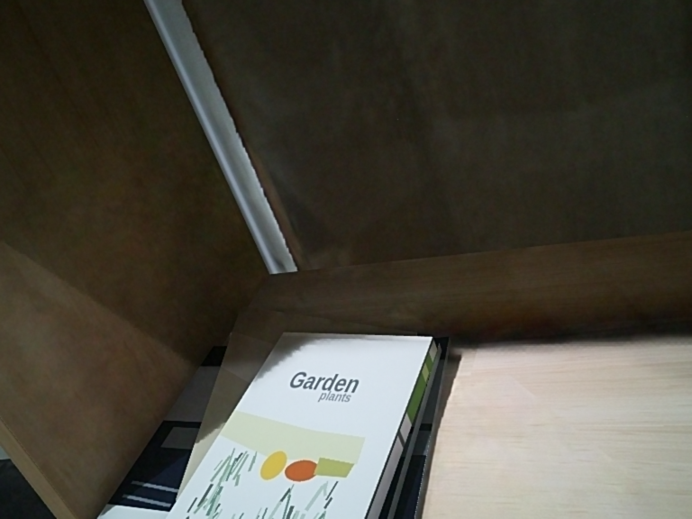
1. Quick one: depth of the booklet at <159, 481>, in inches? Format: JSON
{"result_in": 19.4}
2. Please give distance of pixel <344, 173> from the booklet at <159, 481>. I need it in inches. Format: JSON
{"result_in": 14.4}
3. Is pixel <250, 100> or pixel <605, 332> the nearer one? Format: JSON
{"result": "pixel <605, 332>"}
